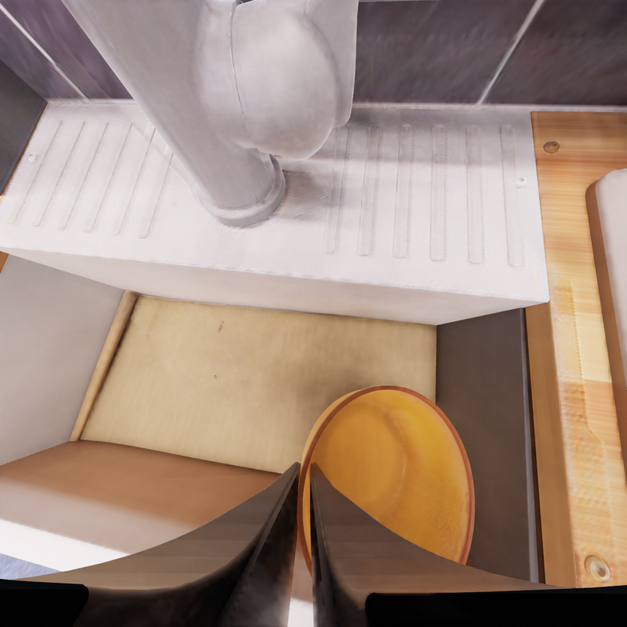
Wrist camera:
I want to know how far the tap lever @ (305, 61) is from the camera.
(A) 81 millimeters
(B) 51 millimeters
B

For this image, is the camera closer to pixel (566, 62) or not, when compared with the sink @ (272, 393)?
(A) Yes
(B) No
A

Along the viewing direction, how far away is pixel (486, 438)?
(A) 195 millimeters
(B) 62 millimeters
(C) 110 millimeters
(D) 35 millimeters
C

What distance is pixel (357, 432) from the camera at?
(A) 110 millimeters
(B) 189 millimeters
A

